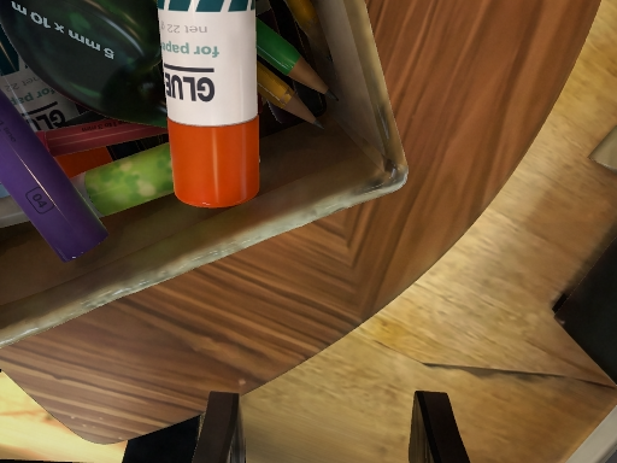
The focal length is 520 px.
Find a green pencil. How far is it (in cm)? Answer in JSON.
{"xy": [282, 59], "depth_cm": 16.2}
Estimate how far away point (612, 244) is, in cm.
136.7
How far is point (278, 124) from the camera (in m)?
0.237
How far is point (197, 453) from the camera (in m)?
0.101
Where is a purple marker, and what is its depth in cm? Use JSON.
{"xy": [31, 168], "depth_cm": 16.5}
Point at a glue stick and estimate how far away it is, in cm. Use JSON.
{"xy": [204, 31], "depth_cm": 13.4}
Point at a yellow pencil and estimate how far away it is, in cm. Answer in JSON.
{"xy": [274, 91], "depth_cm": 16.5}
